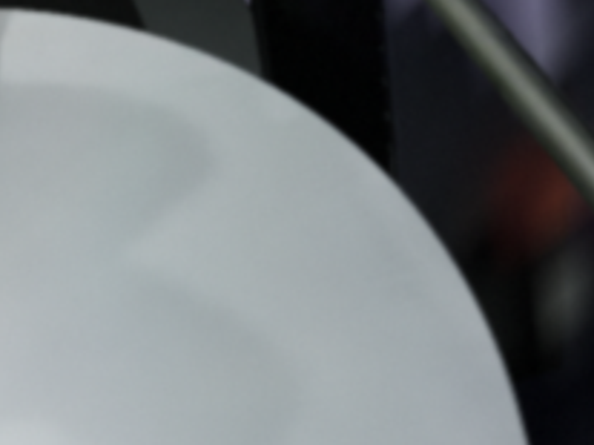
Which is farther away in this picture, pixel [302, 10] or pixel [331, 368]?
Pixel [302, 10]
Work out how far pixel [76, 311] is from pixel [474, 426].
~9.2 inches
Along the viewing direction, how far away is pixel [474, 426]?
~26.7 inches
How far is pixel [7, 308] from me, looking through this camera?
~30.2 inches
Judge whether pixel [76, 311] lies more than 10 inches away from the camera.
Yes
In this picture, how far from the camera is pixel [566, 136]?
~40.7 inches
